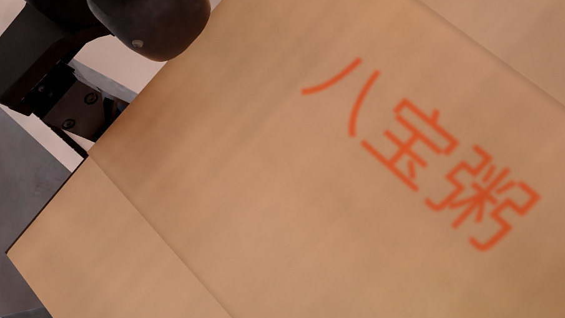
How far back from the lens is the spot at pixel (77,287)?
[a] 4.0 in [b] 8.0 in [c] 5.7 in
b
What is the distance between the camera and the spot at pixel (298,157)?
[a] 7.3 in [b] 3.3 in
a
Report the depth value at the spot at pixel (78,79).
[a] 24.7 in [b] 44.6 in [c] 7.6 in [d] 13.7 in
c
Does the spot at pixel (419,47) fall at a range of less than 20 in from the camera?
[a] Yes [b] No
a
